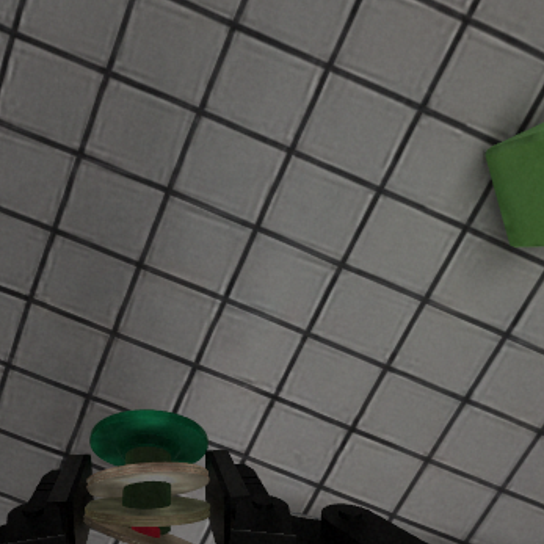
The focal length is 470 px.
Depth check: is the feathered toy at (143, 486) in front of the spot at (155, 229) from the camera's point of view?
yes

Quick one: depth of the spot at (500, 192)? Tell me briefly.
10.7 inches, roughly.

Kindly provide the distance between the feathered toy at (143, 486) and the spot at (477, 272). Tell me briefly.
Just about 8.4 inches.

